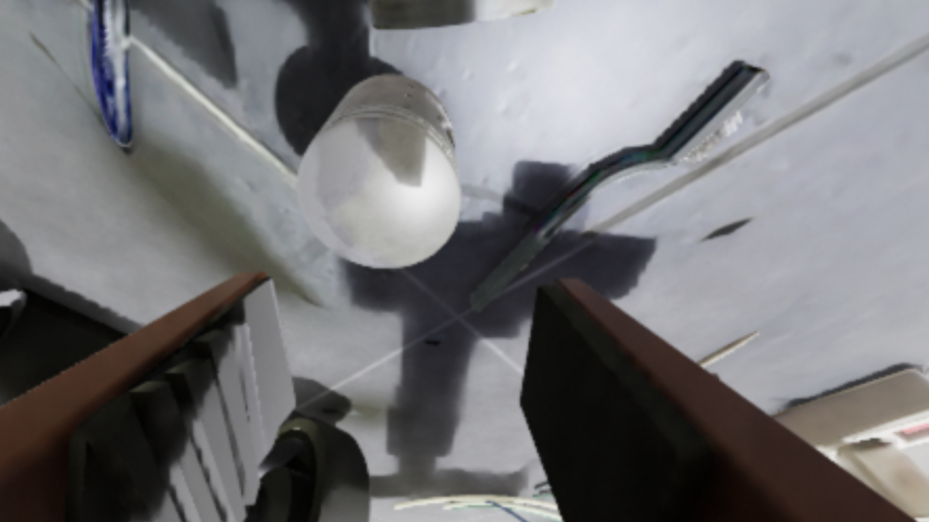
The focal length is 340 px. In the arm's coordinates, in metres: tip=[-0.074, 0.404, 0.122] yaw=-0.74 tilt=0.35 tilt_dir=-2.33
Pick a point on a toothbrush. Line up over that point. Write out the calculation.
Toothbrush: pixel (107, 34)
Where the gripper would land: (419, 185)
Gap right in the picture ≈ -0.119 m
Gap up in the picture ≈ 0.032 m
Picture right, in the arm's axes = (cos(yaw), sin(yaw)) = (cos(-0.74), sin(-0.74)) = (0.738, -0.674)
Picture up, in the arm's axes = (-sin(yaw), cos(yaw)) = (0.674, 0.738)
Move = gap right × picture right + gap up × picture up = -0.119 × (0.738, -0.674) + 0.032 × (0.674, 0.738) = (-0.066, 0.104) m
Target = tip + move = (-0.074, 0.404) + (-0.066, 0.104) = (-0.140, 0.508) m
Length of the move = √((-0.066)² + 0.104²) = 0.123 m
Lined up already (within 0.02 m)? 0.123 ≥ 0.02, so no
